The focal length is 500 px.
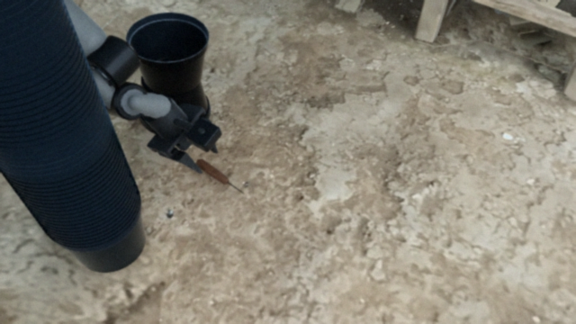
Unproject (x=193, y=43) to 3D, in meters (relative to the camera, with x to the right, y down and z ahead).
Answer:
(-0.184, -0.230, 0.973)

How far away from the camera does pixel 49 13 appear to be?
47.2 centimetres

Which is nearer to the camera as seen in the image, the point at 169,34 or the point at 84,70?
the point at 84,70

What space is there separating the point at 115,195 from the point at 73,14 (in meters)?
0.273

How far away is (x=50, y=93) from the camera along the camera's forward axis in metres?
0.507

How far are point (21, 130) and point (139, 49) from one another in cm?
45.7

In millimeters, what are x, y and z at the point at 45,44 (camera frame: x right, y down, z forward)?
(-231, -112, 477)

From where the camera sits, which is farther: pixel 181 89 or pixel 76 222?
pixel 181 89

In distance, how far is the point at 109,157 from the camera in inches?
24.98

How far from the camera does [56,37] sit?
1.594ft

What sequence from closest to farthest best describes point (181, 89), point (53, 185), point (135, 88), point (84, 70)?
point (84, 70), point (53, 185), point (135, 88), point (181, 89)

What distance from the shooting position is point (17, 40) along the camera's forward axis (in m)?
0.452

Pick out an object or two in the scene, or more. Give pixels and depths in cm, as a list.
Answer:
- black plastic pot (179, 37): 97.5 cm

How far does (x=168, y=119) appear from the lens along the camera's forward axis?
818 mm

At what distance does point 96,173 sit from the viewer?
24.44 inches

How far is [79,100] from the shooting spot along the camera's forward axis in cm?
54.8

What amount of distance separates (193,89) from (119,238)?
34.2cm

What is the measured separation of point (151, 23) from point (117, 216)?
41.6 centimetres
